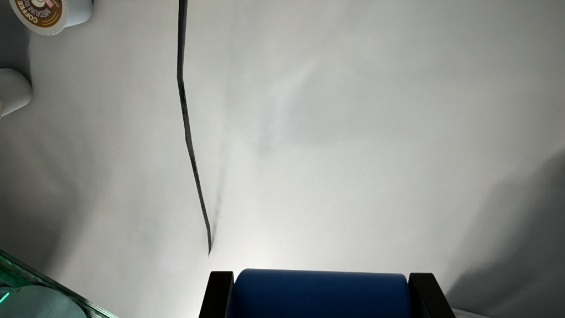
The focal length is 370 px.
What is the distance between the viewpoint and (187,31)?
1.031 ft

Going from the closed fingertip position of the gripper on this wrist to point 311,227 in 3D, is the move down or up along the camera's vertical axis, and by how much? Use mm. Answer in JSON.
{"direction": "down", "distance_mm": 28}

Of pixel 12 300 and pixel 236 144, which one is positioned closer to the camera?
pixel 236 144

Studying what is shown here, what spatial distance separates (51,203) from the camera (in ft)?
1.36

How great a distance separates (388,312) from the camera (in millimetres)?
109

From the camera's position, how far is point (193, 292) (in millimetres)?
442

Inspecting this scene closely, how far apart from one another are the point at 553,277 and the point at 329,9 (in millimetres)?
344

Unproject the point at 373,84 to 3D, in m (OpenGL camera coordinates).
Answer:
(0.078, 0.064, -0.312)

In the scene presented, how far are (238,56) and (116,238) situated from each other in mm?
260

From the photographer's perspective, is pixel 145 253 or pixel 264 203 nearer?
pixel 264 203

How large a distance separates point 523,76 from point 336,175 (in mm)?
174

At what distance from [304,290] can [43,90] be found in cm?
35.5

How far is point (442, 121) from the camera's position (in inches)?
12.48

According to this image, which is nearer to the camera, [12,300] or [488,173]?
[488,173]

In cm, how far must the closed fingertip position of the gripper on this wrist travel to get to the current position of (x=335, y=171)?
23.1

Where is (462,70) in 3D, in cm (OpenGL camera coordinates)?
(14.7, 7.2, -29.8)

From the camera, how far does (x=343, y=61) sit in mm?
307

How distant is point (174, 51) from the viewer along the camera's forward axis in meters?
0.32

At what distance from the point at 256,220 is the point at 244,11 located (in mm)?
205

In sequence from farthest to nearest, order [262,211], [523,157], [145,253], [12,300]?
[12,300]
[145,253]
[262,211]
[523,157]

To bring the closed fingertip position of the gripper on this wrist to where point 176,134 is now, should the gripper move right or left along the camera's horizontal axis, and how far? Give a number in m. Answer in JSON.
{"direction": "left", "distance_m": 0.116}

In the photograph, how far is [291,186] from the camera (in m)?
0.36

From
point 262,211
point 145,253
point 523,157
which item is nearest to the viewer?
point 523,157

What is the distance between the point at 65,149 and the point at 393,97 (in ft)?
1.09

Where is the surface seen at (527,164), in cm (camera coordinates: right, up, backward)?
(21.7, -0.5, -32.3)

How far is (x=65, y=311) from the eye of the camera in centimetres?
58.5

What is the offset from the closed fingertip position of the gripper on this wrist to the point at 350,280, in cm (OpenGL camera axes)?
(1.0, 0.4, 0.6)
